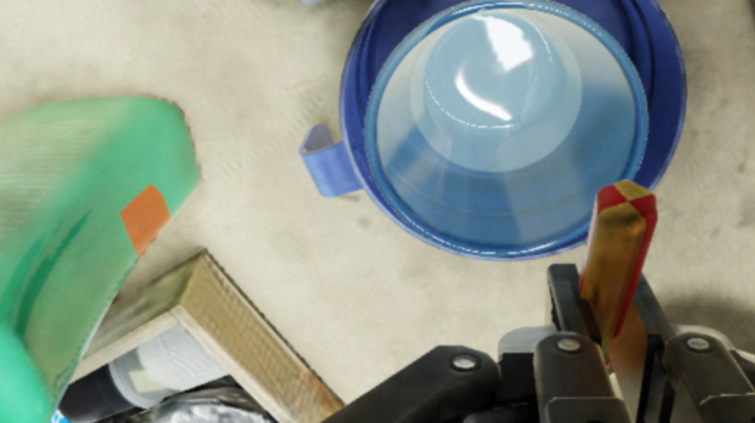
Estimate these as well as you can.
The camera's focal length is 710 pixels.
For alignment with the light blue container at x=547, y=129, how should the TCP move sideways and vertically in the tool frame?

1 millimetre left, then 22 millimetres up

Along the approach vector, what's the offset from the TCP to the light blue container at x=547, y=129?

91 millimetres

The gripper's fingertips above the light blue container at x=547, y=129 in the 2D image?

no

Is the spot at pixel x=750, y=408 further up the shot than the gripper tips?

no

